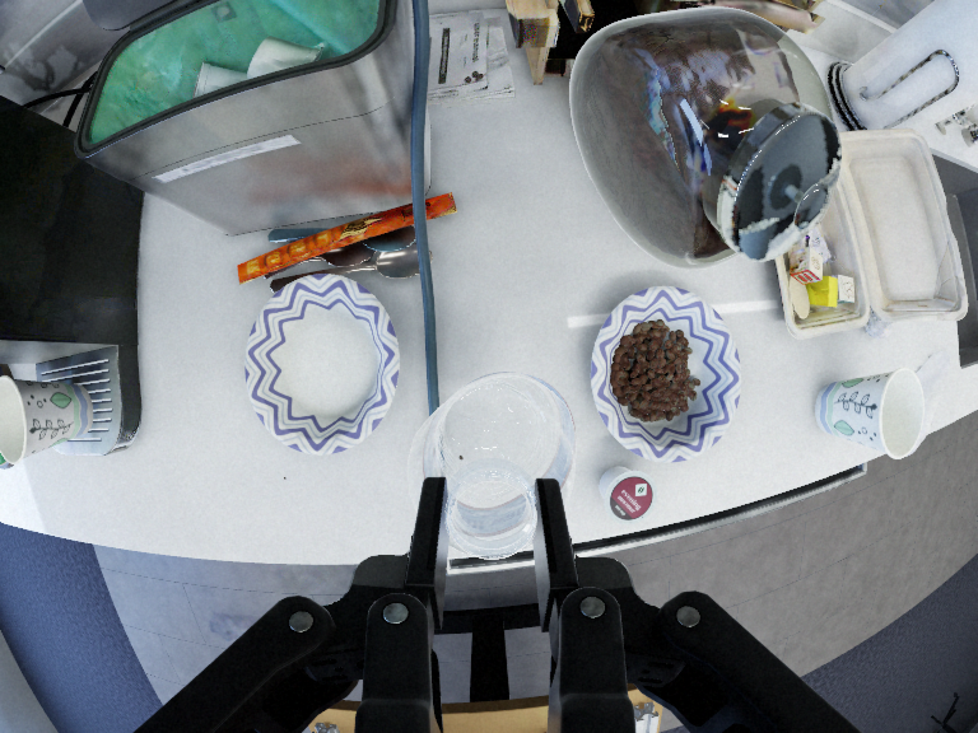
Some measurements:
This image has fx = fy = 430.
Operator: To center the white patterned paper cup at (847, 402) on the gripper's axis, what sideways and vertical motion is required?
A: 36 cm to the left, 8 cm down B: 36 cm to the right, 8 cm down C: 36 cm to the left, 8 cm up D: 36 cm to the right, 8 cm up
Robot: B
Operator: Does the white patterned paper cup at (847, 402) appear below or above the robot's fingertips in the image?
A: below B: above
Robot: B
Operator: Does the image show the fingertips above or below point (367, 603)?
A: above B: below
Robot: A
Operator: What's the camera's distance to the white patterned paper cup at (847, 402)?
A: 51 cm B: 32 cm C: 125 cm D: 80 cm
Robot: B
